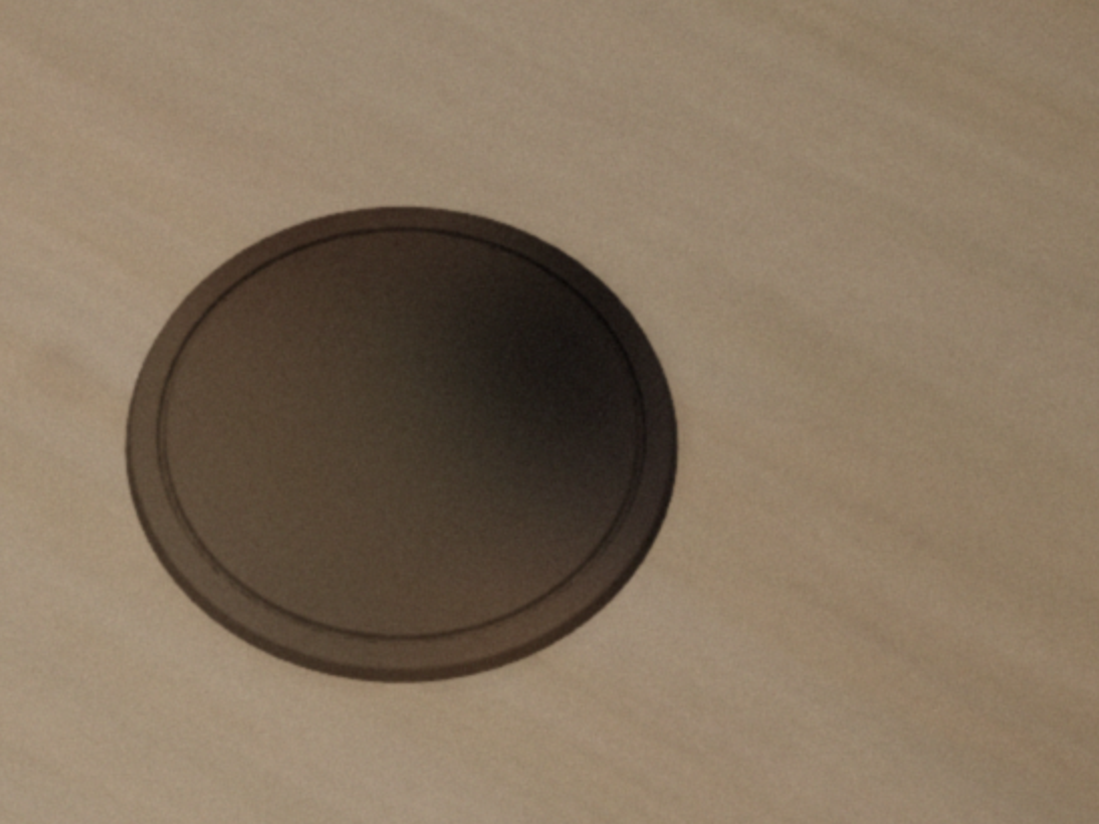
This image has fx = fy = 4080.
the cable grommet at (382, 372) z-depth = 36.1 centimetres
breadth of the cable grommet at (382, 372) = 4.8 centimetres
